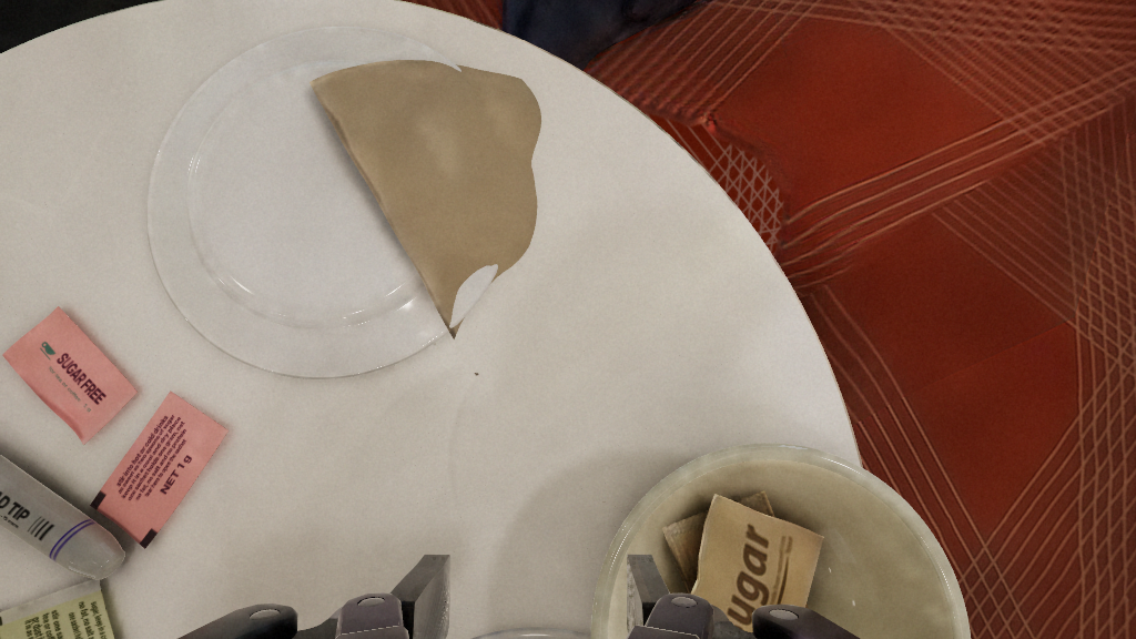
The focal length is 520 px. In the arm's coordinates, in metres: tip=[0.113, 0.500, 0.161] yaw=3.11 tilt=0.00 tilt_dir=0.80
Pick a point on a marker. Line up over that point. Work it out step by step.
Marker: at (29, 520)
Where the gripper would land: (550, 513)
Gap right in the picture ≈ -0.229 m
Gap up in the picture ≈ 0.000 m
Picture right, in the arm's axes = (cos(yaw), sin(yaw)) = (cos(3.11), sin(3.11)) = (-1.000, 0.032)
Picture up, in the arm's axes = (-sin(yaw), cos(yaw)) = (-0.032, -1.000)
Move = gap right * picture right + gap up * picture up = -0.229 * (-1.000, 0.032) + 0.000 * (-0.032, -1.000) = (0.229, -0.007) m
New position = tip + move = (0.113, 0.500) + (0.229, -0.007) = (0.342, 0.493) m
Distance to move = sqrt(0.229^2 + (-0.007)^2) = 0.229 m
Lined up before moving (within 0.02 m)? 0.229 >= 0.02, so no
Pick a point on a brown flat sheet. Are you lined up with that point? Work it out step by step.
Brown flat sheet: at (470, 201)
Where the gripper would land: (550, 513)
Gap right in the picture ≈ -0.040 m
Gap up in the picture ≈ 0.151 m
Picture right, in the arm's axes = (cos(yaw), sin(yaw)) = (cos(3.11), sin(3.11)) = (-1.000, 0.032)
Picture up, in the arm's axes = (-sin(yaw), cos(yaw)) = (-0.032, -1.000)
Move = gap right * picture right + gap up * picture up = -0.040 * (-1.000, 0.032) + 0.151 * (-0.032, -1.000) = (0.035, -0.152) m
New position = tip + move = (0.113, 0.500) + (0.035, -0.152) = (0.148, 0.348) m
Distance to move = sqrt(0.035^2 + (-0.152)^2) = 0.156 m
Lined up (within 0.02 m)? 0.156 >= 0.02, so no
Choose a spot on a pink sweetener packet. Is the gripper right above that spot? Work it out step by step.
Pink sweetener packet: at (54, 355)
Where the gripper would land: (550, 513)
Gap right in the picture ≈ -0.241 m
Gap up in the picture ≈ 0.073 m
Picture right, in the arm's axes = (cos(yaw), sin(yaw)) = (cos(3.11), sin(3.11)) = (-1.000, 0.032)
Picture up, in the arm's axes = (-sin(yaw), cos(yaw)) = (-0.032, -1.000)
Move = gap right * picture right + gap up * picture up = -0.241 * (-1.000, 0.032) + 0.073 * (-0.032, -1.000) = (0.239, -0.081) m
New position = tip + move = (0.113, 0.500) + (0.239, -0.081) = (0.352, 0.419) m
Distance to move = sqrt(0.239^2 + (-0.081)^2) = 0.252 m
Lined up (within 0.02 m)? 0.252 >= 0.02, so no
